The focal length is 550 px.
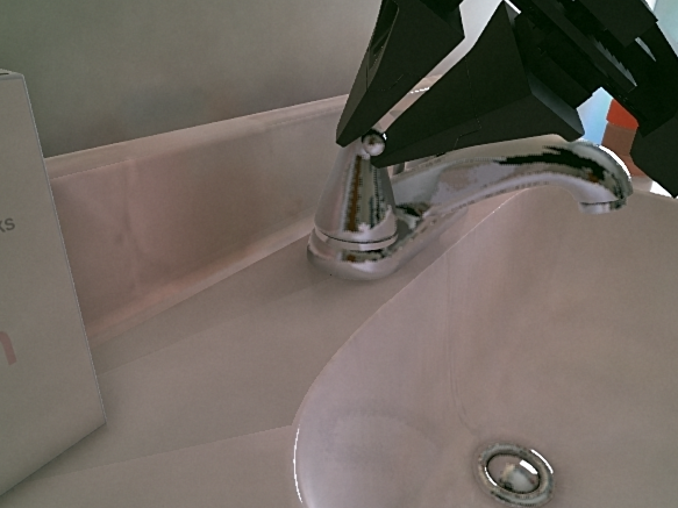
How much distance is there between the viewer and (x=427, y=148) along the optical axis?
0.652 feet

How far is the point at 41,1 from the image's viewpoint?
19.5 cm

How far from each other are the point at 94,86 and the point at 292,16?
125mm

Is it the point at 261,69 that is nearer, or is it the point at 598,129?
the point at 261,69

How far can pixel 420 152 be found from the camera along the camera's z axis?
20.2cm

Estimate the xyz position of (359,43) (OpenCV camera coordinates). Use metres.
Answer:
(0.014, -0.139, 0.366)

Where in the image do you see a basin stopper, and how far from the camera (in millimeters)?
[500,471], 344 millimeters

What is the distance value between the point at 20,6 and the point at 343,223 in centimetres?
14.6

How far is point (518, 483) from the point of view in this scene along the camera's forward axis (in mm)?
337

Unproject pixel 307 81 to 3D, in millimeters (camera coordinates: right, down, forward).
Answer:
(-18, -102, 331)

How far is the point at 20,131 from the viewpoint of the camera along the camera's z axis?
137 millimetres

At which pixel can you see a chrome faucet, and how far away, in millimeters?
(495, 165), 271 millimeters

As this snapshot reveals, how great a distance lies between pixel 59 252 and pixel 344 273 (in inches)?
5.52

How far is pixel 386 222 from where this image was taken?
268mm

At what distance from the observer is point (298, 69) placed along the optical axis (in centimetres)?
32.0

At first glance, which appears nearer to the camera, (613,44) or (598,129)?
(613,44)

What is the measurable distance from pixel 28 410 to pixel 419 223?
0.651ft

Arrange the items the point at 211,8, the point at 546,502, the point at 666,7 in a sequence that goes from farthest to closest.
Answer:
the point at 666,7 → the point at 546,502 → the point at 211,8

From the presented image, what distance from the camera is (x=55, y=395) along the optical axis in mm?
160
